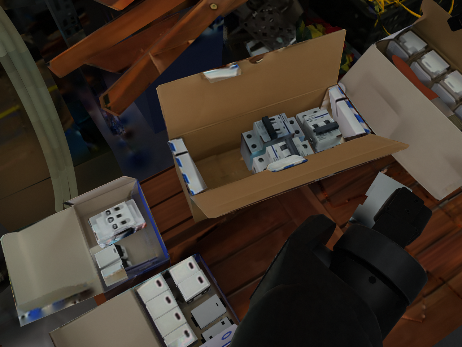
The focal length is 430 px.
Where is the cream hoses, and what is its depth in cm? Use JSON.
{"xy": [37, 82], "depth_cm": 82.4}
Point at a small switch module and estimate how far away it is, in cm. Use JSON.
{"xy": [204, 311], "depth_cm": 57.1}
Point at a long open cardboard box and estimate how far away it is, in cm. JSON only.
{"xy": [299, 75], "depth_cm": 62.0}
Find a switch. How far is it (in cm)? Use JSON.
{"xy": [188, 270], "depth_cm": 58.6}
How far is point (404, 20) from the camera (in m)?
1.23
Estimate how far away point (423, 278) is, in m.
0.27
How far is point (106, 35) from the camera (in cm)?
78.8
